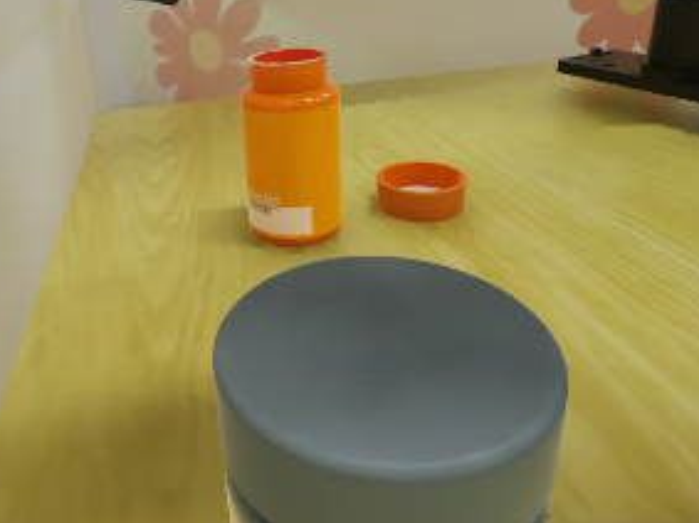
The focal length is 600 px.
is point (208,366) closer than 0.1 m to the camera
no

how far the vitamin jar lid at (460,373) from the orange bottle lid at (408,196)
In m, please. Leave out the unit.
0.257

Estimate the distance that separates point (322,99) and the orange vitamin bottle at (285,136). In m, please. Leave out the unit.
0.025

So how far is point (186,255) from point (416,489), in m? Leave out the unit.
0.259

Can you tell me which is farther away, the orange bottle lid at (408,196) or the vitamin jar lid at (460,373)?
orange bottle lid

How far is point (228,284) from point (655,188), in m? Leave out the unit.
0.258

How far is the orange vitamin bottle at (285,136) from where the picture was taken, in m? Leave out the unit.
0.284

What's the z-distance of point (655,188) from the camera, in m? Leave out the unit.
0.385

